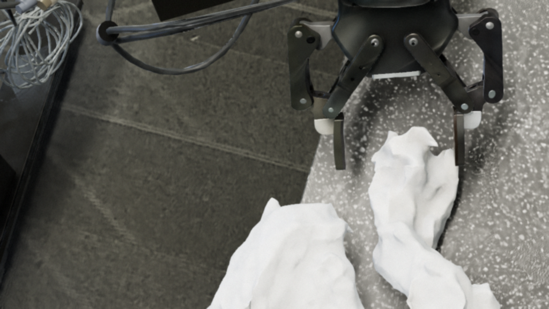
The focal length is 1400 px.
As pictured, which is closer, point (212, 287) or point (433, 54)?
point (433, 54)

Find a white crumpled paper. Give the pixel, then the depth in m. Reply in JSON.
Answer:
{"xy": [406, 183], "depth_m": 0.959}

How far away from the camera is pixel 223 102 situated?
6.437 feet

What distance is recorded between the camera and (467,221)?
100.2 centimetres

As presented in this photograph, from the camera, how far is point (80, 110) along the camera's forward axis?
197.8cm

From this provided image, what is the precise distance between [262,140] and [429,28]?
3.354 ft

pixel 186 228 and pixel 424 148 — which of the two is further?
pixel 186 228

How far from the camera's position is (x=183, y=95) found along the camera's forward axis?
1971 mm

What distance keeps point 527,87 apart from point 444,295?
19.4 cm

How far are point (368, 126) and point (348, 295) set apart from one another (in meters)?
0.148

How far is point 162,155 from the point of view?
6.392 ft

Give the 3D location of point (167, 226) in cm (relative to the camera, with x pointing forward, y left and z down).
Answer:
(191.9, 14.6, 9.9)

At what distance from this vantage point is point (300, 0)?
199.5cm

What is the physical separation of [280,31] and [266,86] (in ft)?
0.273

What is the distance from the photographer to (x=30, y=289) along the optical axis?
1.911 metres

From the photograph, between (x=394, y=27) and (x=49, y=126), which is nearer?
(x=394, y=27)

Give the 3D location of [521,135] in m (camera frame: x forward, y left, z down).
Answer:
(1.017, -0.179, -0.013)

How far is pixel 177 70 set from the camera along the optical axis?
982 mm
